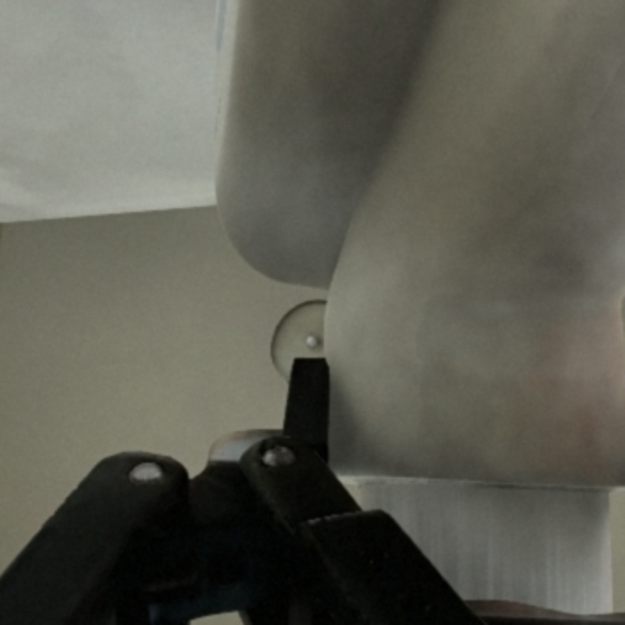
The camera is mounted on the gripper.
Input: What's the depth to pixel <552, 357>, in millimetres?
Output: ~136 mm
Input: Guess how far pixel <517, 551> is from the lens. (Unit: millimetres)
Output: ~133 mm
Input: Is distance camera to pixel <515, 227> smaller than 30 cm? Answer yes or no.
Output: yes
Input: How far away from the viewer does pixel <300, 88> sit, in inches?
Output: ~6.0 in
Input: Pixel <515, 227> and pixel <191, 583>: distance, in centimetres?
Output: ~6.9 cm
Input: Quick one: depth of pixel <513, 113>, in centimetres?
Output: ~11.6 cm
